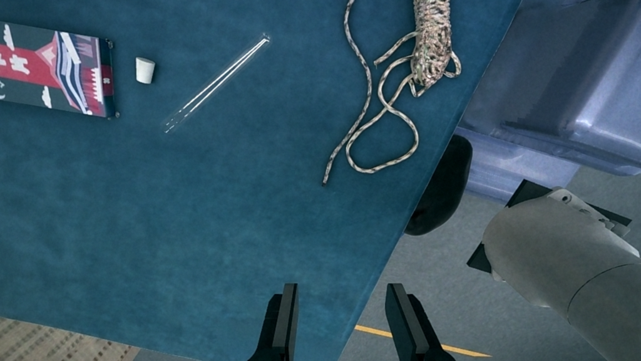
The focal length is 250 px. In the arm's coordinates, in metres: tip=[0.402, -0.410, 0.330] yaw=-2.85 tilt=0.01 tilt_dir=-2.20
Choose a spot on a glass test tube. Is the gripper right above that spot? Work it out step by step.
Glass test tube: pixel (203, 92)
Where the gripper would land: (327, 166)
Error right in the picture ≈ -0.163 m
Error up in the picture ≈ 0.102 m
Picture right, in the arm's axes = (cos(yaw), sin(yaw)) = (cos(-2.85), sin(-2.85)) = (-0.958, -0.287)
Picture up, in the arm's axes = (-sin(yaw), cos(yaw)) = (0.287, -0.958)
Move = error right * picture right + error up * picture up = -0.163 * (-0.958, -0.287) + 0.102 * (0.287, -0.958) = (0.185, -0.051) m
New position = tip + move = (0.402, -0.410) + (0.185, -0.051) = (0.587, -0.461) m
Distance to move = sqrt(0.185^2 + (-0.051)^2) = 0.192 m
Lined up (within 0.02 m)? 0.192 >= 0.02, so no
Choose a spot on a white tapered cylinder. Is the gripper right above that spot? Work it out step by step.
White tapered cylinder: pixel (142, 75)
Where the gripper would land: (327, 166)
Error right in the picture ≈ -0.238 m
Error up in the picture ≈ 0.123 m
Picture right, in the arm's axes = (cos(yaw), sin(yaw)) = (cos(-2.85), sin(-2.85)) = (-0.958, -0.287)
Picture up, in the arm's axes = (-sin(yaw), cos(yaw)) = (0.287, -0.958)
Move = error right * picture right + error up * picture up = -0.238 * (-0.958, -0.287) + 0.123 * (0.287, -0.958) = (0.263, -0.050) m
New position = tip + move = (0.402, -0.410) + (0.263, -0.050) = (0.665, -0.460) m
Distance to move = sqrt(0.263^2 + (-0.050)^2) = 0.268 m
Lined up (within 0.02 m)? 0.268 >= 0.02, so no
